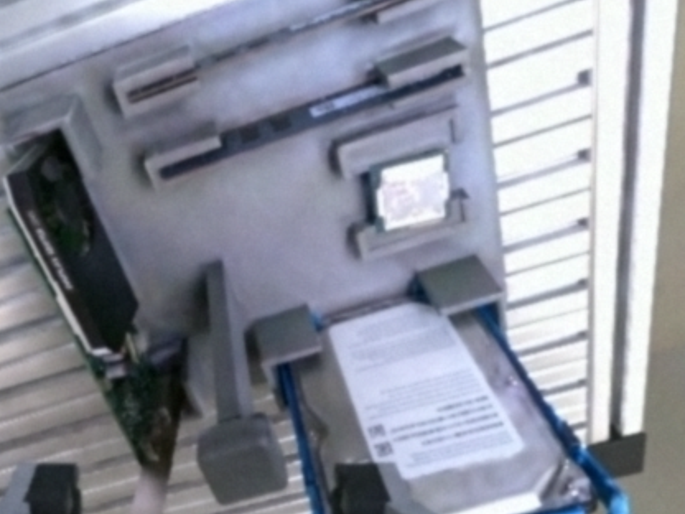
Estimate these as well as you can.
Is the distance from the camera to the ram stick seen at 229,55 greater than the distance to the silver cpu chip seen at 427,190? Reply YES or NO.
NO.
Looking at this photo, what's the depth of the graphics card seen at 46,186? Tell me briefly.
The depth is 251mm.
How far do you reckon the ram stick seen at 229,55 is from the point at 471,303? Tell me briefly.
Roughly 169mm.
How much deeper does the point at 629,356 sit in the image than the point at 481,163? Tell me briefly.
102mm.
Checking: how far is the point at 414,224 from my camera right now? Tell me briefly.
It's roughly 352mm from the lens.
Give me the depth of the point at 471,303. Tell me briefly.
Depth: 348mm.
